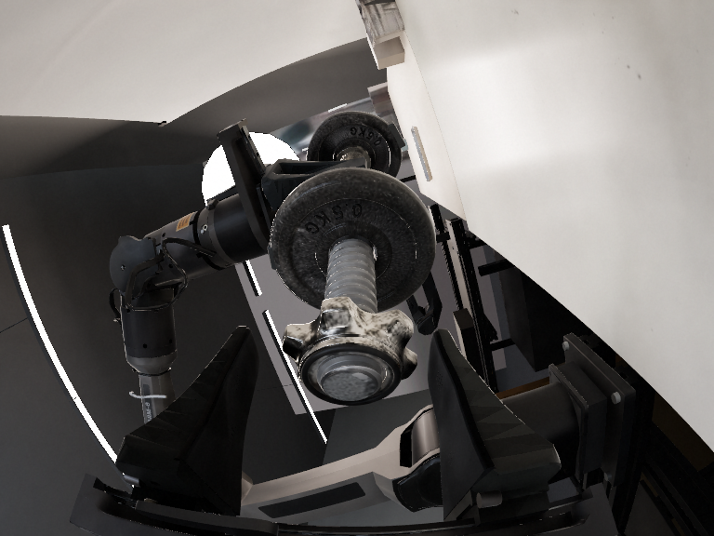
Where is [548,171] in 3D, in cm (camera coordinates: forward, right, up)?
(29.3, 18.3, 9.2)

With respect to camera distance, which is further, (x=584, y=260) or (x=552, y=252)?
(x=552, y=252)

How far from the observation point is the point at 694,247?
0.12 m

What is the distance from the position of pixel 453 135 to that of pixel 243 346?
67.7cm

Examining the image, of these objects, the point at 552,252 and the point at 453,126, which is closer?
the point at 552,252

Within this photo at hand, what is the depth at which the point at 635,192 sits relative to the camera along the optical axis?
0.17 meters

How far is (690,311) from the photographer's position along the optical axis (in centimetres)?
13.4

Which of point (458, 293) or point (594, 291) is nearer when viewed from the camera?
point (594, 291)

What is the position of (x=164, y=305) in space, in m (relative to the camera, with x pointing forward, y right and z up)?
(0.228, -0.140, -0.027)

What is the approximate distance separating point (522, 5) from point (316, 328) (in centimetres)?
28.9

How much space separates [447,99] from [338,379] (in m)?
0.63

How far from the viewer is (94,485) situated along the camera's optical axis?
2.91 inches

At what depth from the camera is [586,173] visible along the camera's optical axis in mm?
224

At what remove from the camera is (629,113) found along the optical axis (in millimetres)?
146

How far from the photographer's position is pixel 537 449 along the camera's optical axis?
0.07 metres

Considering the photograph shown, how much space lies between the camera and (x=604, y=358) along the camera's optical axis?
0.919 feet

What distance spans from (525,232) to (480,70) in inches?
8.48
